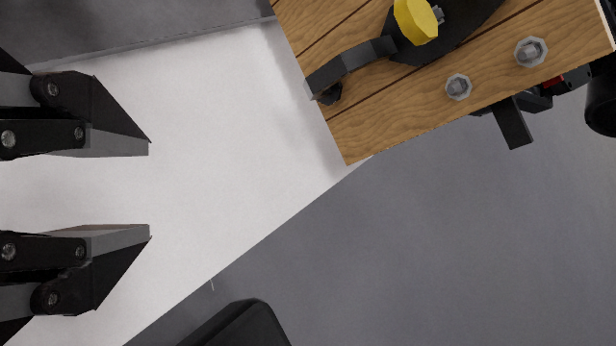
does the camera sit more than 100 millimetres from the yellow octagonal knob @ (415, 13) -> yes
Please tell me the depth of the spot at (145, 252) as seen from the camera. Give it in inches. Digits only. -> 9.4
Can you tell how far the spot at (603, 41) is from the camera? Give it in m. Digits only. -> 0.207
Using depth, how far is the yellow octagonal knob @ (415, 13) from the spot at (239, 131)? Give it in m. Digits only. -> 0.150
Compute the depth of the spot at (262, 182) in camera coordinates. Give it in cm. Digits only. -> 31.0
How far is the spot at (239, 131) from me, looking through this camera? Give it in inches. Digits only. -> 12.2
